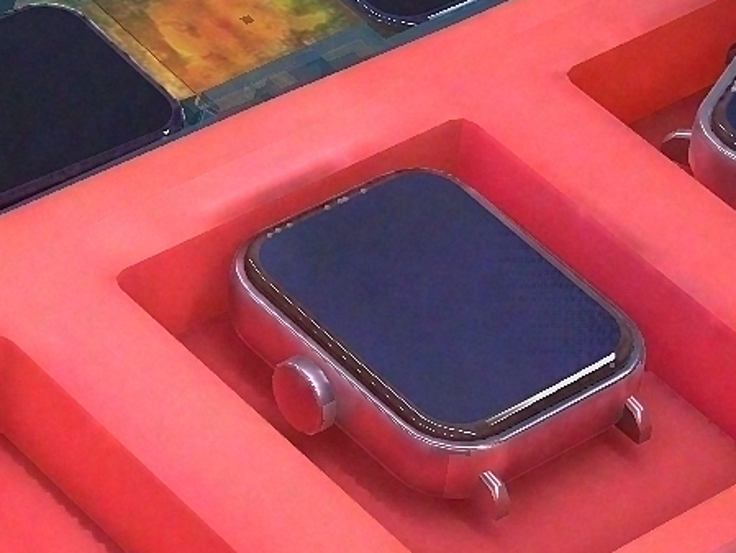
(1) How far does the camera sit from the finished watch at (x=443, y=407)?
Solution: Its depth is about 453 mm.
(2) Please report the distance between the lens and the spot at (x=320, y=228).
Solution: 473 mm, roughly.
(3) How far is the spot at (x=323, y=84) from where the picture was taken?
Solution: Close to 492 mm.
(4) Can you tell how far the spot at (x=156, y=516) is from the camera?
Solution: The camera is 440 mm from the spot at (x=156, y=516).
(5) Estimate the camera's range to the spot at (x=341, y=324).
Solution: Roughly 461 mm.
(6) What's the range from the camera to the spot at (x=245, y=457)?
Solution: Depth: 441 mm.
(7) From this vantage point, how far off is the spot at (x=497, y=488)?
Solution: Maybe 452 mm.
(8) Estimate the camera's range to the spot at (x=230, y=373).
Solution: Close to 472 mm.
